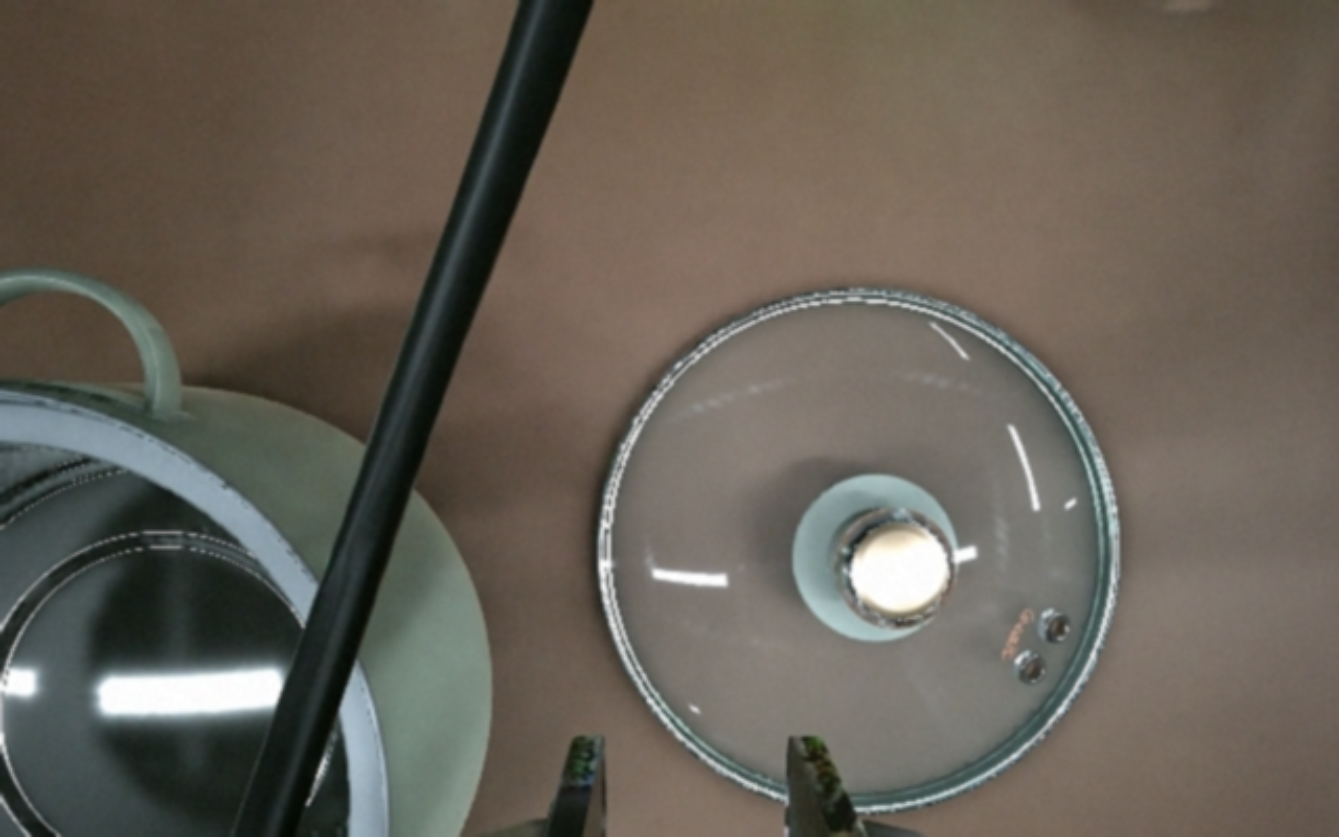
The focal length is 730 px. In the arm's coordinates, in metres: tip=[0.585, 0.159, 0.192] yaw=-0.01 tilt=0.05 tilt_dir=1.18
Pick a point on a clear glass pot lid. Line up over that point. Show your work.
Clear glass pot lid: at (764, 528)
Going straight down, the gripper lands at: (671, 592)
Offset right in the picture ≈ 0.039 m
Offset up in the picture ≈ 0.028 m
Picture right, in the arm's axes = (cos(yaw), sin(yaw)) = (cos(-0.01), sin(-0.01)) = (1.000, -0.010)
Picture up, in the arm's axes = (-sin(yaw), cos(yaw)) = (0.010, 1.000)
Move = offset right · picture right + offset up · picture up = 0.039 · (1.000, -0.010) + 0.028 · (0.010, 1.000) = (0.039, 0.028) m
Goal = tip + move = (0.585, 0.159) + (0.039, 0.028) = (0.624, 0.187) m
Length of the move = √(0.039² + 0.028²) = 0.048 m
Lined up already (within 0.02 m)? 0.048 ≥ 0.02, so no
